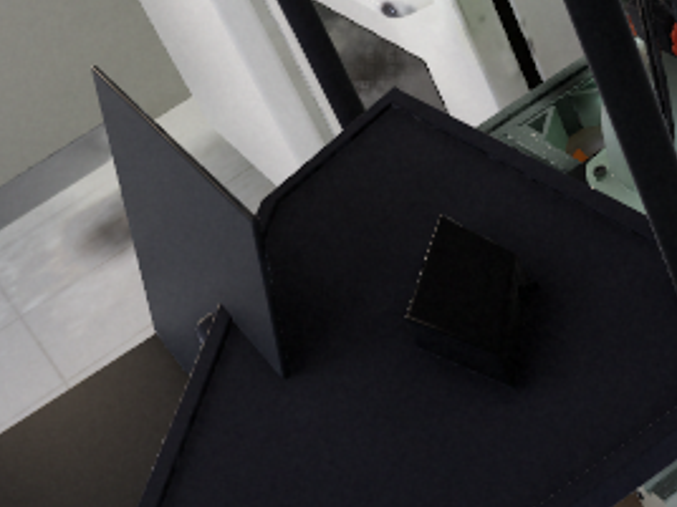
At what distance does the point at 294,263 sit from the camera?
44.30 inches

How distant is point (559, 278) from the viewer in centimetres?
98.5

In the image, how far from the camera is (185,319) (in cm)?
124.6

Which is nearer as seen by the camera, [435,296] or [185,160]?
[435,296]

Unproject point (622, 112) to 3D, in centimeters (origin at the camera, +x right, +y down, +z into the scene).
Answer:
(15.5, -7.7, 83.9)

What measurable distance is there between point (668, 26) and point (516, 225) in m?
0.184

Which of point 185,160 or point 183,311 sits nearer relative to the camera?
point 185,160

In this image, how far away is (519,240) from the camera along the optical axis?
1035mm

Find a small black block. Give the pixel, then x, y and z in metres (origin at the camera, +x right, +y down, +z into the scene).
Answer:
(461, 273), at (0.077, 0.013, 0.981)

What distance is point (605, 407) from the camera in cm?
87.4

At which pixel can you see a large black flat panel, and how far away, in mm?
(418, 457), 906 mm

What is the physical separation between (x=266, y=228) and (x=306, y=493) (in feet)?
0.983

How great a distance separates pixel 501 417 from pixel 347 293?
19.8 centimetres

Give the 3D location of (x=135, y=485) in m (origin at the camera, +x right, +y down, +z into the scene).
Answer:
(-0.155, 0.178, 1.223)

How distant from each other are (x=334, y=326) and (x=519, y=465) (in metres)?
0.216

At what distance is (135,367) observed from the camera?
135.8 centimetres

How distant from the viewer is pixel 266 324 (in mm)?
1015

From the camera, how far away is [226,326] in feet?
3.573
